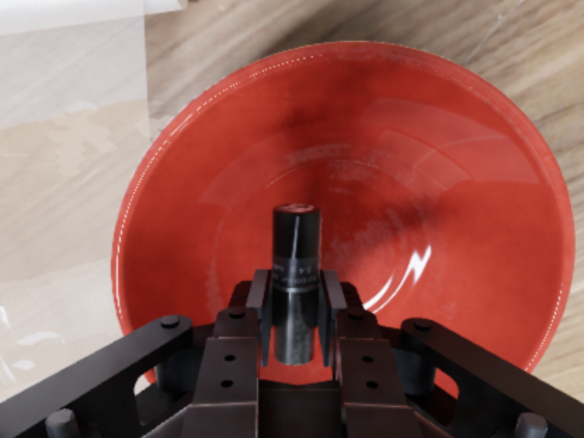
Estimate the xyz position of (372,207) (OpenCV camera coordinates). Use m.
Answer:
(0.036, -0.003, 0.183)

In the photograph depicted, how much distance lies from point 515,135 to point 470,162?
24mm

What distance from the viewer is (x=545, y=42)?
174 millimetres

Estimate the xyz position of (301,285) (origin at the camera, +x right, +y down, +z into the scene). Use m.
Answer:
(0.003, 0.025, 0.143)

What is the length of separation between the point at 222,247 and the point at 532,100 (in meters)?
0.148

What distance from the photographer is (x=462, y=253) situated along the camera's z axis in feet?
0.575

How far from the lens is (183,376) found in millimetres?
107

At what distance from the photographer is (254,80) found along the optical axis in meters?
0.124

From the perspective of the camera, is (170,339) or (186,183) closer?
(170,339)

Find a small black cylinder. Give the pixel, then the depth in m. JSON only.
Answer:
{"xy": [301, 235], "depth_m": 0.139}

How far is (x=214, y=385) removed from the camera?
0.247ft

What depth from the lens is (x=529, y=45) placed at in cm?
17.5

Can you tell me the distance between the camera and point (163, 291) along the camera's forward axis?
0.159 m

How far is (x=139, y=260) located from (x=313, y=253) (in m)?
0.063

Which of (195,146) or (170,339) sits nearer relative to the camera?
(170,339)

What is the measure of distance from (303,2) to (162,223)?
0.335 ft

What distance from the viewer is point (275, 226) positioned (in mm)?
142

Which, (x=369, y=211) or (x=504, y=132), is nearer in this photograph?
(x=504, y=132)
